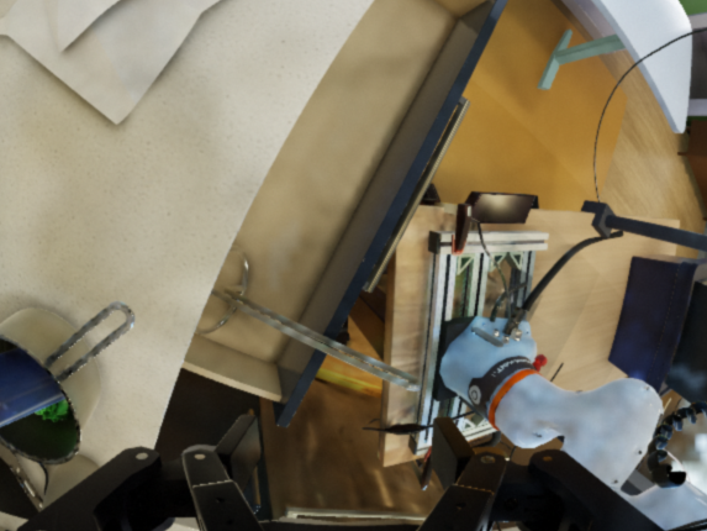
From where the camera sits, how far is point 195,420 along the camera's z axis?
2.443 ft

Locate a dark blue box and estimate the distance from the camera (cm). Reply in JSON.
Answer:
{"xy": [652, 294], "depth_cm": 74.5}

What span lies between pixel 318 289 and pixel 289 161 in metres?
0.210

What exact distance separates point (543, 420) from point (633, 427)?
0.133 m

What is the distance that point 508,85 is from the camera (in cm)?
139.3

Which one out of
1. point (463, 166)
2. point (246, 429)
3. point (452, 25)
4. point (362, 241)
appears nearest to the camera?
point (246, 429)

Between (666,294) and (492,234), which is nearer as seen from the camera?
(492,234)

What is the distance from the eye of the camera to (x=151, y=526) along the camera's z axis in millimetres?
73

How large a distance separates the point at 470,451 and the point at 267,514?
0.700 meters

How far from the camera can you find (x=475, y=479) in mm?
79

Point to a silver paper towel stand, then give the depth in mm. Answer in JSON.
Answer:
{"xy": [284, 329], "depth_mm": 430}

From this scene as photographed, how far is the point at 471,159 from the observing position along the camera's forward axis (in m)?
1.426

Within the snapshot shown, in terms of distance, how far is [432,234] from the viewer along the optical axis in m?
0.602

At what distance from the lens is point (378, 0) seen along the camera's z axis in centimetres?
48.3

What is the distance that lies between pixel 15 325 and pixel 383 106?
1.977 feet

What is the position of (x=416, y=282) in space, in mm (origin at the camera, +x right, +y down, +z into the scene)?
(116, 31, 632)

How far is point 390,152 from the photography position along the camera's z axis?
1.758 feet

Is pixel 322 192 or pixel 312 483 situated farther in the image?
pixel 312 483

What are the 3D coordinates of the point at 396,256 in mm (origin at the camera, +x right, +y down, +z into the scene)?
(76, -16, 608)
